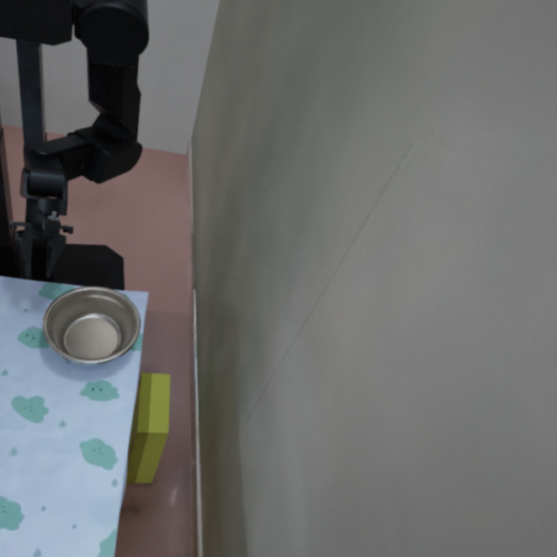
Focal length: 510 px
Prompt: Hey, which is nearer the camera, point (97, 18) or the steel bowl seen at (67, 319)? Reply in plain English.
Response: Point (97, 18).

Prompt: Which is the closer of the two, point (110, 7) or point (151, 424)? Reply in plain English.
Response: Point (110, 7) is closer.

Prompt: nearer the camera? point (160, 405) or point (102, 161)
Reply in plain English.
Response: Point (102, 161) is closest.

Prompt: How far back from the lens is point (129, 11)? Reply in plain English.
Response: That's 84.3 cm.

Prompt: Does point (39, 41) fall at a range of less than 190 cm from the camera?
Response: yes

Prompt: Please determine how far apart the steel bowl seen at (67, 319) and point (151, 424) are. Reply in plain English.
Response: I'd say 48.1 cm.

